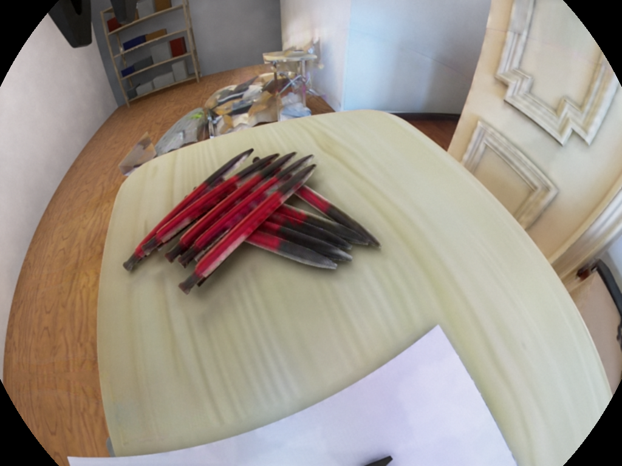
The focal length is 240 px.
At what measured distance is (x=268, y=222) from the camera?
6.44 inches

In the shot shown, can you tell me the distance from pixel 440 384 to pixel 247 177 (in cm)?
20.1

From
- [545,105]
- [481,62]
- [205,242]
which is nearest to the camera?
[205,242]

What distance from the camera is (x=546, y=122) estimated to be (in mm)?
335

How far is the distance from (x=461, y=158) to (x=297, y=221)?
788mm

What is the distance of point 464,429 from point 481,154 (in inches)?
31.23

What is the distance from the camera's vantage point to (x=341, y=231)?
16.0 cm

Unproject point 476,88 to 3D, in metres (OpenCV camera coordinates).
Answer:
(0.523, -0.456, 0.520)

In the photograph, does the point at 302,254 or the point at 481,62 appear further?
the point at 481,62

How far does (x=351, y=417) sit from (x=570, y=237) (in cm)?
70.9

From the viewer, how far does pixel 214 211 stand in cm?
15.7

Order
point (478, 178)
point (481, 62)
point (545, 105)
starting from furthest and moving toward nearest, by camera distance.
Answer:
1. point (478, 178)
2. point (481, 62)
3. point (545, 105)

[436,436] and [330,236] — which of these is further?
[330,236]

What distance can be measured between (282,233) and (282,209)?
0.072 ft

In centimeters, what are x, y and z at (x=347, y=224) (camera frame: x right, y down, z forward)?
(2.5, -0.6, 16.5)

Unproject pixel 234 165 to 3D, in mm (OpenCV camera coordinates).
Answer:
(-64, -56, 185)

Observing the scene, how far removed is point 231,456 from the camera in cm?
7.9

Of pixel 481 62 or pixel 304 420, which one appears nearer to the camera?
pixel 304 420

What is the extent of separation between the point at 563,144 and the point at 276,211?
68.8cm

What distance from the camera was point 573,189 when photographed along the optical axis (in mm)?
316

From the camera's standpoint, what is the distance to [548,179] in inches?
15.28

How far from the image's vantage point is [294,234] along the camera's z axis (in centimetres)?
15.7

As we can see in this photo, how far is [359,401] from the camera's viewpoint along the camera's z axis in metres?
0.100
